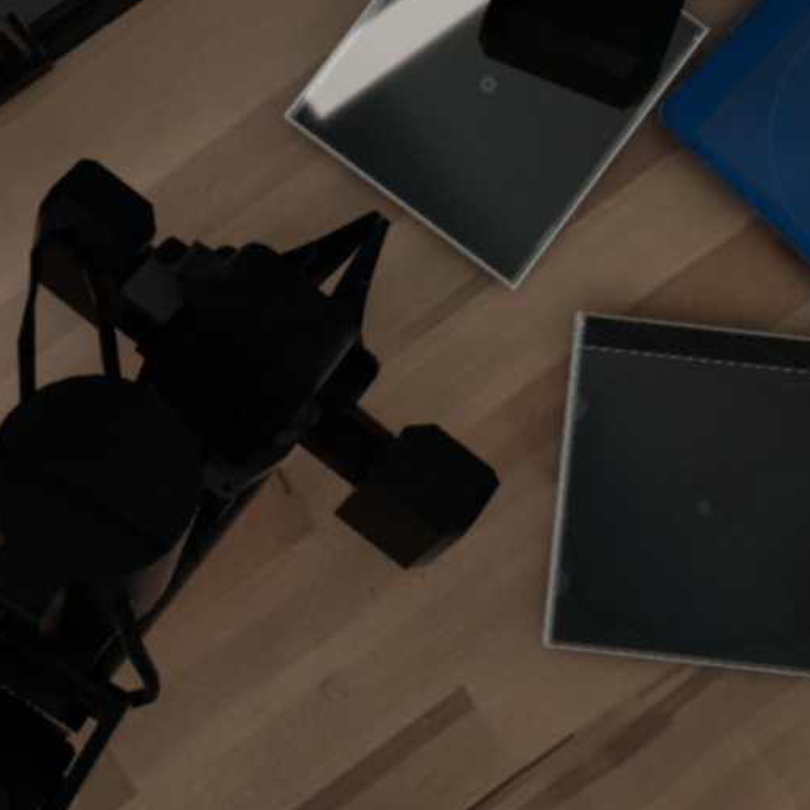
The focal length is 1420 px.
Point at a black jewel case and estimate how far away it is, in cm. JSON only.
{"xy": [659, 430], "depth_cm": 60.7}
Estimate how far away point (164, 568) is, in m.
0.387
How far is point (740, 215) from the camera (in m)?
0.625
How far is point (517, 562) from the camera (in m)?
0.612
